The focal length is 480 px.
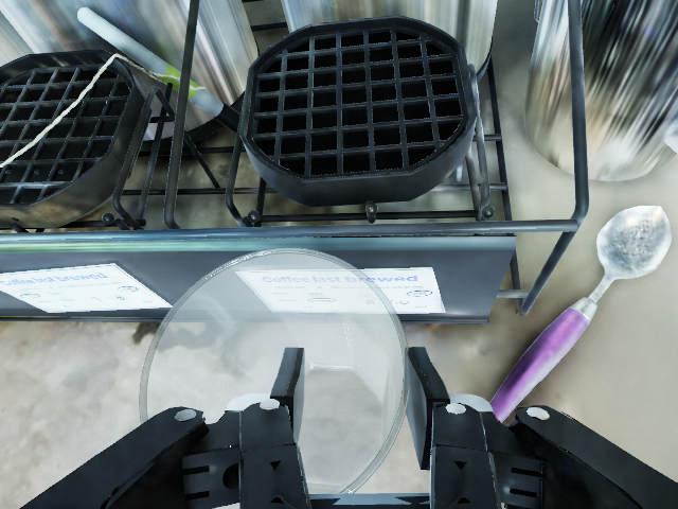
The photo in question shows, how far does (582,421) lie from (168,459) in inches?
8.63

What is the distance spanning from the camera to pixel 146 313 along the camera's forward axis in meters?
0.303

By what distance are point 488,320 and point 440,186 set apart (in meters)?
0.096

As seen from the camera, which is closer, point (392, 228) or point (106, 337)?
point (392, 228)

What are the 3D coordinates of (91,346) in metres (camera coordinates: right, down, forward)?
(-0.159, 0.059, 0.308)

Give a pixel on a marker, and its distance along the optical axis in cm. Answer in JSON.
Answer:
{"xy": [134, 49], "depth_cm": 27.3}

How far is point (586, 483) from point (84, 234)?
20.8 cm

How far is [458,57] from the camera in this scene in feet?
0.773

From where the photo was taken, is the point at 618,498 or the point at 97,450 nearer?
the point at 618,498

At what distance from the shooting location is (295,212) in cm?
33.4

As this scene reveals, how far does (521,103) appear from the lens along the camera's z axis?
0.350 metres

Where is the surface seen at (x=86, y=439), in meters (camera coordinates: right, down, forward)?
(-0.148, 0.108, 0.280)

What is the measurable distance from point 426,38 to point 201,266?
0.522ft

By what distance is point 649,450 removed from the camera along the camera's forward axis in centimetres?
23.5

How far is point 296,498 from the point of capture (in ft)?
0.267

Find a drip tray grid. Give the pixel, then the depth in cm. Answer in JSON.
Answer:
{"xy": [66, 142], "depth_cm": 24.1}

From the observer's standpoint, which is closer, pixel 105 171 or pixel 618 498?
pixel 618 498

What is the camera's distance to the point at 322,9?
0.276 m

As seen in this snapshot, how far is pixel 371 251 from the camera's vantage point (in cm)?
20.4
